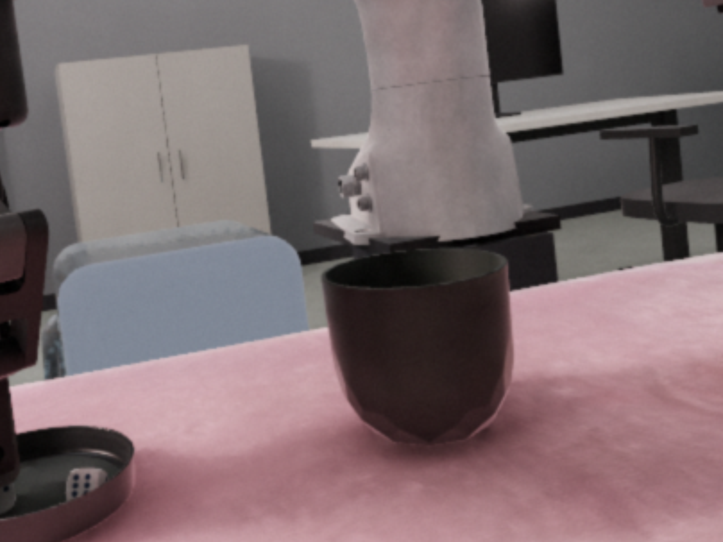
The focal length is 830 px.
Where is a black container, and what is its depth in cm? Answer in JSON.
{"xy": [433, 344], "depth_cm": 30.4}
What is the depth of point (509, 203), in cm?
75.0
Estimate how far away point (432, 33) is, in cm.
72.6
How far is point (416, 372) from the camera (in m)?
0.31
